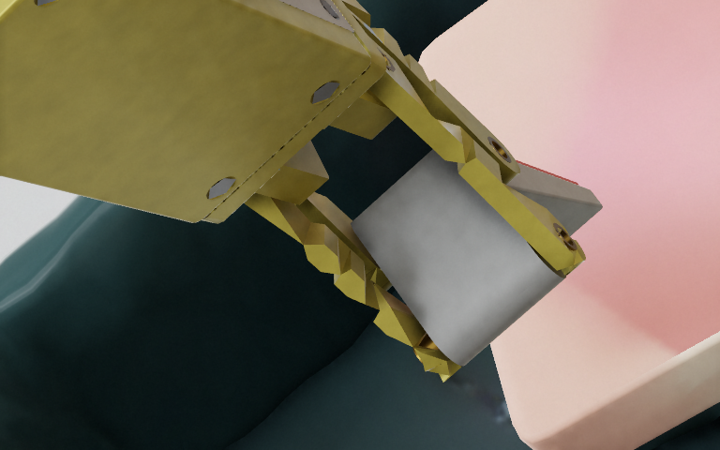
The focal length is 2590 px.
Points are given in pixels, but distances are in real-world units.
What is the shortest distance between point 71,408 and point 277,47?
765 millimetres

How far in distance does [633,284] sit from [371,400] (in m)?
0.326

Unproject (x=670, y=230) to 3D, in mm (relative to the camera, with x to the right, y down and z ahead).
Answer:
(114, 2, 947)

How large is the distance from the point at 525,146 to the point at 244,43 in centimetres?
60.6

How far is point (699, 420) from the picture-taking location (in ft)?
3.955

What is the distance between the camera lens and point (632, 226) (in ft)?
3.125

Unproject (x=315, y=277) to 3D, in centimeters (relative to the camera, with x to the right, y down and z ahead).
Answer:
(-2.1, 2.5, 120.6)

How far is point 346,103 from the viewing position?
0.411 m

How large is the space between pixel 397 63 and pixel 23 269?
0.661 m

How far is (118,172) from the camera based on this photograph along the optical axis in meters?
0.384

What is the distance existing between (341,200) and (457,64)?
0.183m

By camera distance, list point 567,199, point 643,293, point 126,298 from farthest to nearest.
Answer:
point 126,298 → point 643,293 → point 567,199

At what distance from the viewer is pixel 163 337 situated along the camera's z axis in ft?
3.745

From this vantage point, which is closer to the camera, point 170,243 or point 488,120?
point 488,120

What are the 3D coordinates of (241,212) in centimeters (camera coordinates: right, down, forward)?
(-5.1, -0.5, 112.0)

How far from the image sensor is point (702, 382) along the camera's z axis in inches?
37.92

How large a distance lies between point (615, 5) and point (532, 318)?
125mm

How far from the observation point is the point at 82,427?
113.9 centimetres

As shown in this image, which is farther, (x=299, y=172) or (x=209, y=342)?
(x=209, y=342)

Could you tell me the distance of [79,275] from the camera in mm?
1079

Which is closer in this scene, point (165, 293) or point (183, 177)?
point (183, 177)

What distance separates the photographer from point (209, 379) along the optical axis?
1199 mm

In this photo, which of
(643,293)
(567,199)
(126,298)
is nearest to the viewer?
(567,199)
